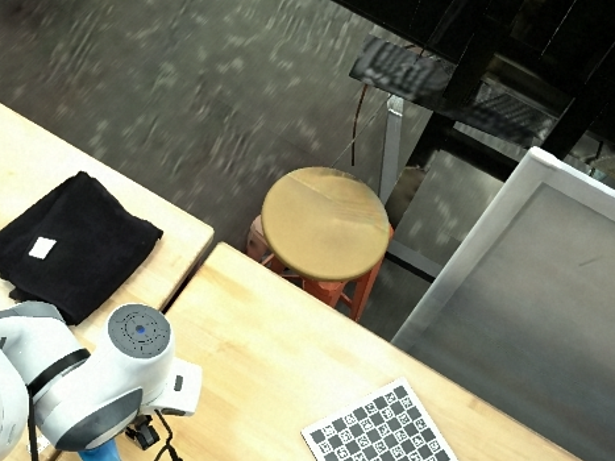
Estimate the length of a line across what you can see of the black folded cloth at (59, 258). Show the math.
True size ≈ 23.3 cm
Edges: (13, 299), (122, 204)
Size in the image = √((122 - 13)² + (299 - 204)²) = 145 px
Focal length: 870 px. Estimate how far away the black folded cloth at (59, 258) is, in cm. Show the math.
Distance = focal length × true size / size in the image = 870 × 23.3 / 145 = 139.8 cm
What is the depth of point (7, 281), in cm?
139.0
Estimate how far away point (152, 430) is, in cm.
115.9
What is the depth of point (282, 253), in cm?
177.6
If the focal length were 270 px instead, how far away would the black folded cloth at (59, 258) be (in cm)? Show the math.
Distance = focal length × true size / size in the image = 270 × 23.3 / 145 = 43.4 cm
